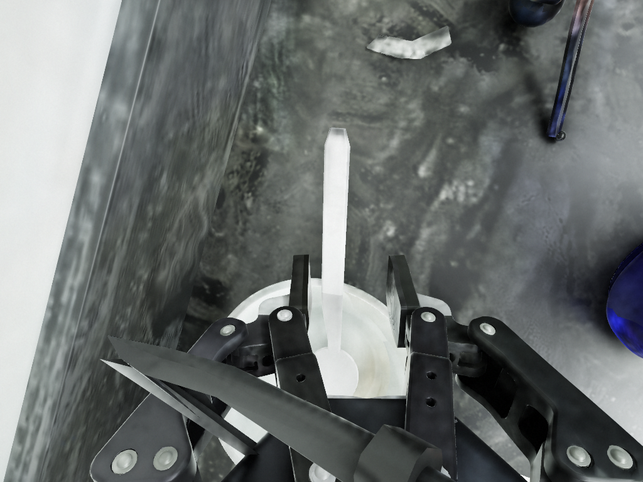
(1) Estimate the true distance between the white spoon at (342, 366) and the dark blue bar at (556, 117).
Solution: 185 mm
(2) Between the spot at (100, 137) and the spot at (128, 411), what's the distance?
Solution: 160 mm
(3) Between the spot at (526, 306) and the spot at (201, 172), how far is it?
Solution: 207 mm
